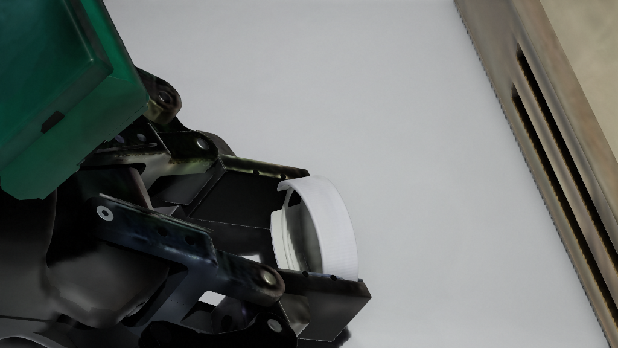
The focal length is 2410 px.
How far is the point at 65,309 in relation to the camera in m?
0.622

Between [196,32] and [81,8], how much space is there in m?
0.275

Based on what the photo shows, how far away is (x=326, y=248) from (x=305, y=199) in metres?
0.016

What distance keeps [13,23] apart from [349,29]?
286mm

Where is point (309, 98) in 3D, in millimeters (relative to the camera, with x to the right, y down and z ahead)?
(0, -25, 799)

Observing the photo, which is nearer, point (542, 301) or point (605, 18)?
point (542, 301)

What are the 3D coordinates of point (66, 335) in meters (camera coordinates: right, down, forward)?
(-0.064, 0.042, 0.633)

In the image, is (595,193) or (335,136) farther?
(335,136)

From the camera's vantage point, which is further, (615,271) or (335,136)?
(335,136)

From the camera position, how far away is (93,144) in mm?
543

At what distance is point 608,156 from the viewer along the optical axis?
724mm

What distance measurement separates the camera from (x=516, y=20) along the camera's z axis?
758mm

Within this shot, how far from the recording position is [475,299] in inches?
29.71

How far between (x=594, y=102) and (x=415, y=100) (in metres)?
0.059

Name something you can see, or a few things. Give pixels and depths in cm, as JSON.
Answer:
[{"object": "white lid", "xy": [307, 245], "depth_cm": 73.3}]

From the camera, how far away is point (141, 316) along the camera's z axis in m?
0.670

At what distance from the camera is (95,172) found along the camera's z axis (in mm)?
664

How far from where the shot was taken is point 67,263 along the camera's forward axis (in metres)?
0.628
